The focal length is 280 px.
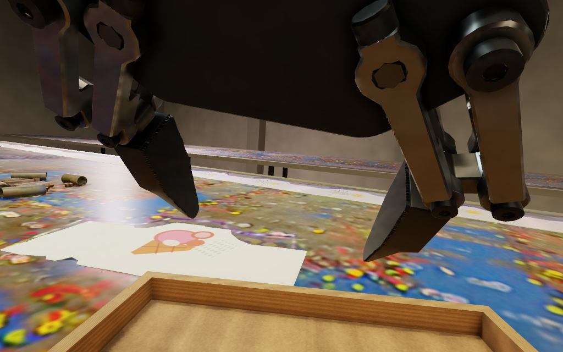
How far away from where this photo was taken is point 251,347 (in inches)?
6.27

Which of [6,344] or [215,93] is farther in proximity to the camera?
[6,344]

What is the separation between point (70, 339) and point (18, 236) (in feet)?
0.894

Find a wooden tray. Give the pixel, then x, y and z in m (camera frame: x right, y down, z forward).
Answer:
(109, 327), at (-0.097, 0.085, 0.156)

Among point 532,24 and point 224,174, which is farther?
point 224,174

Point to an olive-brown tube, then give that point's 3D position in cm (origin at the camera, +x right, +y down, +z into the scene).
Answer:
(18, 189), at (-46.4, 2.4, 48.9)

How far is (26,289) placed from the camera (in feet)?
0.713

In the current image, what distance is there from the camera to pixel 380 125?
6.0 centimetres

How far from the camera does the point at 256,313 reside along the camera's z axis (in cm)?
19.1

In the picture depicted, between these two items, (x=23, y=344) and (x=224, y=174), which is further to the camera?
(x=224, y=174)

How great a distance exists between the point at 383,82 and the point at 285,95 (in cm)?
2.2

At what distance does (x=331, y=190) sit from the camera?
76.4 cm

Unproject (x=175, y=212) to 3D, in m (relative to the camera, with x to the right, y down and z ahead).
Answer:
(-0.175, 0.060, 0.455)

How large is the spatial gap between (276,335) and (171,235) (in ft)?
0.744

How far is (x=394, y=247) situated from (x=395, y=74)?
0.075m

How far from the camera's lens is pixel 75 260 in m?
0.269

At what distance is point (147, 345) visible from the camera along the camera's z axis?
0.513ft

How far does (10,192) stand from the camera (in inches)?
18.86

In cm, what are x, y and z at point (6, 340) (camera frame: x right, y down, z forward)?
(-16.3, 9.8, 16.4)
